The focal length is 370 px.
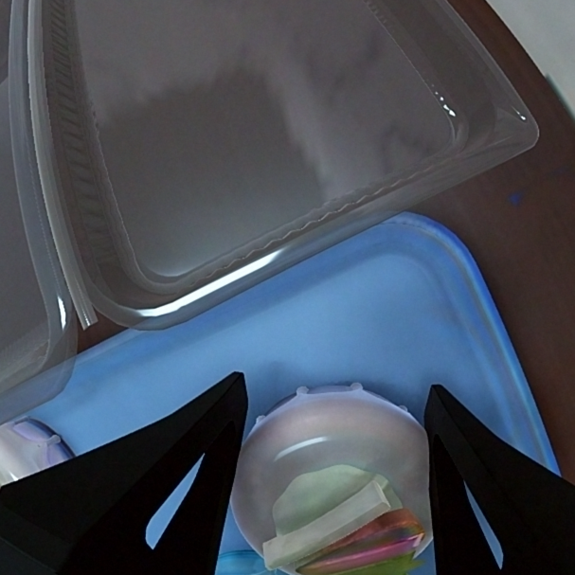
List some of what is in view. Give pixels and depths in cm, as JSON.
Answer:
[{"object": "clear plastic takeout box", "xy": [63, 180], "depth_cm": 10.6}, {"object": "pink cupcake", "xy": [322, 480], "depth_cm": 9.1}]

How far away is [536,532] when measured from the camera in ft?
0.12

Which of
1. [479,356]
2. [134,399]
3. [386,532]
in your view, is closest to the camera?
[386,532]

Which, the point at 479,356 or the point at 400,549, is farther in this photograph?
the point at 479,356

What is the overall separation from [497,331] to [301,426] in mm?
68

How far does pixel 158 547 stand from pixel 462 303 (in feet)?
0.39

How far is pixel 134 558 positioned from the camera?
4.8 centimetres

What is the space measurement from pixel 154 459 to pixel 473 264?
0.10 metres

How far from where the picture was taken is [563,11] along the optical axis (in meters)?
0.09

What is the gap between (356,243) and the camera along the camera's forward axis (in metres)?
0.12

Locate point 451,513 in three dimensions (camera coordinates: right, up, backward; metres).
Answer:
(0.038, -0.059, -0.076)

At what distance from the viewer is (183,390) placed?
13.7 cm

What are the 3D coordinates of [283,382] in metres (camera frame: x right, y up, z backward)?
(-0.002, -0.034, -0.131)

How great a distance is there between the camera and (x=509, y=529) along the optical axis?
43 mm

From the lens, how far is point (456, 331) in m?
0.12

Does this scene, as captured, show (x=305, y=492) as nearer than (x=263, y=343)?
Yes

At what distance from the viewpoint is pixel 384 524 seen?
0.08 m

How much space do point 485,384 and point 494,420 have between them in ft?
0.05
